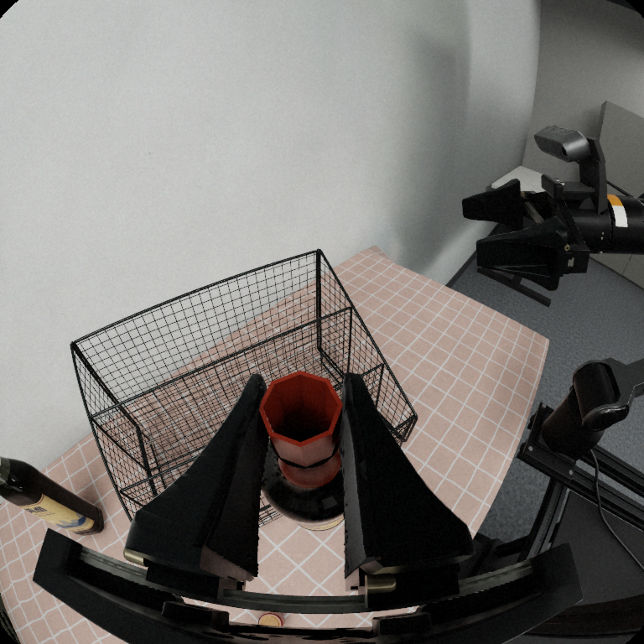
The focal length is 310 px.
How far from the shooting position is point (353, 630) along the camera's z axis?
53 millimetres

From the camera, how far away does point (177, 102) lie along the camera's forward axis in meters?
0.31

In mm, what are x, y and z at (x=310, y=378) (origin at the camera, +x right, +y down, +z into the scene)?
(-4, 18, 96)

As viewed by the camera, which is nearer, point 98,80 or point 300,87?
point 98,80

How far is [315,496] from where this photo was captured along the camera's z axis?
0.421 feet

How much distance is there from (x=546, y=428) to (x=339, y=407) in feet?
1.64

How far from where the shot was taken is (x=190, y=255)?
0.46 m

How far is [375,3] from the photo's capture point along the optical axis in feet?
1.37

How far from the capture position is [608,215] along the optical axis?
0.17 m

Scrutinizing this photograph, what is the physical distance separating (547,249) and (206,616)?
0.883ft

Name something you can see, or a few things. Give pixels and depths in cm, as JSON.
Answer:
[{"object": "dark seasoning bottle", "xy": [45, 495], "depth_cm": 21.4}, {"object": "black wire rack", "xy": [402, 437], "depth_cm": 38.5}]

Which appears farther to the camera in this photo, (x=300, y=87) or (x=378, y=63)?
(x=378, y=63)

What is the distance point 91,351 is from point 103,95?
14.58 inches

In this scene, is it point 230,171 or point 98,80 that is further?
point 230,171

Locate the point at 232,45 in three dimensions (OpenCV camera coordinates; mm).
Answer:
(-134, -415, 311)

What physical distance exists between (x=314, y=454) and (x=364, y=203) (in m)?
0.78

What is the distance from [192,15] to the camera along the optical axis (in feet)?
0.78

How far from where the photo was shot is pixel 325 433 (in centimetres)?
8.3
